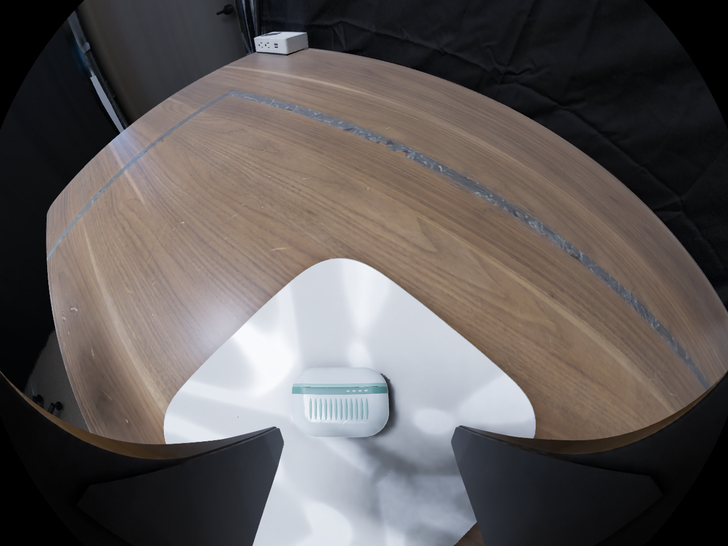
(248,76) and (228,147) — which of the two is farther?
(248,76)

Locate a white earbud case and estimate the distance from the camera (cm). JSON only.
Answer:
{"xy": [321, 404], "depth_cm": 14.4}

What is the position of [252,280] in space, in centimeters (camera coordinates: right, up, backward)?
(-9.4, -0.6, -21.3)

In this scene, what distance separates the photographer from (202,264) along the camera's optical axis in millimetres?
219

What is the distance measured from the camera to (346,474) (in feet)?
0.465

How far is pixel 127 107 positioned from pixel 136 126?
4.061 ft

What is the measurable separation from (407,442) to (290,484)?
0.275 ft

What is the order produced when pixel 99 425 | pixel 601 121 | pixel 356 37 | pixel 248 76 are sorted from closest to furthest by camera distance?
pixel 99 425 < pixel 601 121 < pixel 248 76 < pixel 356 37

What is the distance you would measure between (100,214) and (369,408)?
44.3cm

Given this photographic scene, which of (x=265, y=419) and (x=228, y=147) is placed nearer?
(x=265, y=419)

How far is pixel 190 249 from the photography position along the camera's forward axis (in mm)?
227

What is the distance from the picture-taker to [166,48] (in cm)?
87.5

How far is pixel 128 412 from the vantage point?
0.497ft

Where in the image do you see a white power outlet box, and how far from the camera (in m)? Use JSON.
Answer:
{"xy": [272, 46], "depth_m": 0.475}

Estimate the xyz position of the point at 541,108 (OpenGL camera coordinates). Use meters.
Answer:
(0.315, 0.292, -0.343)

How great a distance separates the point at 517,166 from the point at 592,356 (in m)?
0.241

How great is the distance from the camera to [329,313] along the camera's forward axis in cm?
18.6

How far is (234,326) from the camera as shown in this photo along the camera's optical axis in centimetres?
19.4

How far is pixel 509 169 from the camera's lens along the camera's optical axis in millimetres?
283
